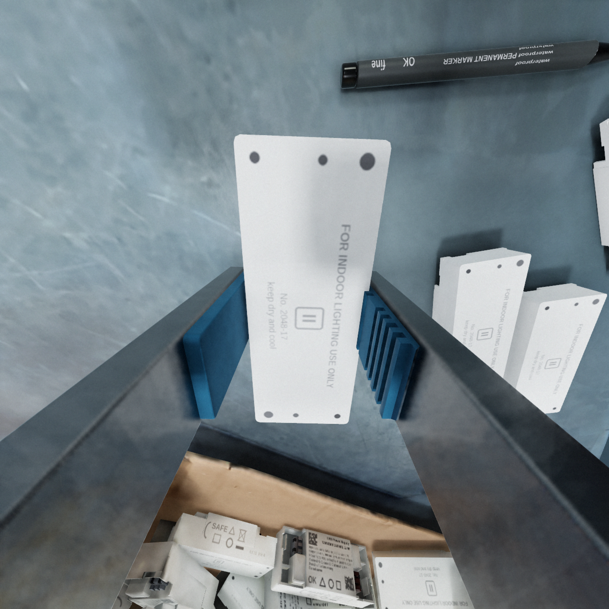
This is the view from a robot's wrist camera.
- Across and up/down, how far is the black marker pen at <472, 61> from where the TCP is pointing, in inches? A rough figure will do.
- Aligning the claw with the black marker pen at <472, 61> in the gripper's frame takes 3 inches to the right and 4 inches up.
- If I'm looking through this camera, how far away is the black marker pen at <472, 61>, in inches? A rough figure will do.
- The distance from the camera to the black marker pen at <472, 61> is 4 inches.
- Looking down from my wrist, is the white driver at <234, 553> off to my left? Yes or no?
- Yes
- What's the depth to the white driver at <234, 553>, in inches? A rough figure will do.
- The white driver at <234, 553> sits 8 inches from the camera.
